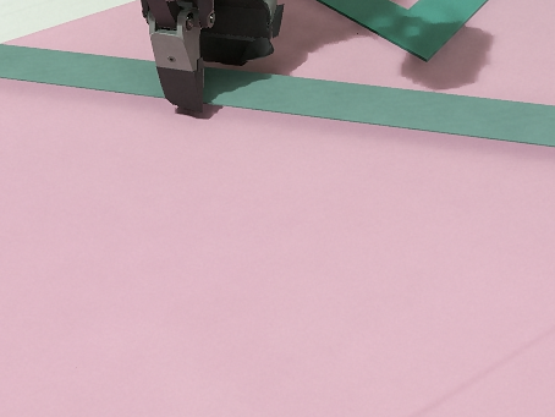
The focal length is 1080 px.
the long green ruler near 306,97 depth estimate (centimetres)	56.4
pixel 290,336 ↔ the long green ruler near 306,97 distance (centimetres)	18.5
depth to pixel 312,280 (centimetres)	44.3
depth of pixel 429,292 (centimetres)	43.4
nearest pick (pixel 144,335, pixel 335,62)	pixel 144,335
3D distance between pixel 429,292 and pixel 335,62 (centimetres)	22.1
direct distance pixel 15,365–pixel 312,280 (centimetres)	12.3
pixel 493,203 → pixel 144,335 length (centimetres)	17.1
